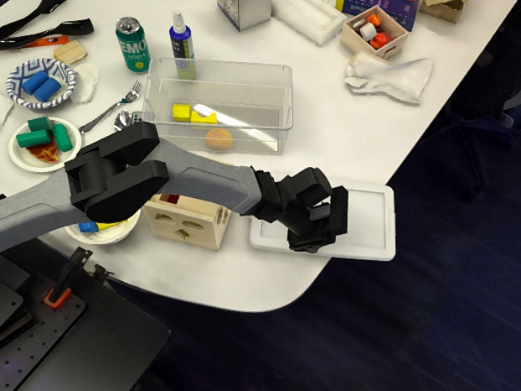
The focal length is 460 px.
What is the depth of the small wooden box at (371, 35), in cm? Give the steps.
Actual span ≈ 15.6 cm
Edges: (352, 18), (394, 55)
Span in pixels = √((394 − 352)² + (55 − 18)²) = 56 px
Depth = focal length × actual span ÷ span in pixels = 460 × 15.6 ÷ 56 = 128.1 cm
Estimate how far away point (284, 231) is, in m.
1.02
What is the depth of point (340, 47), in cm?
130.6
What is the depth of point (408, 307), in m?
1.83
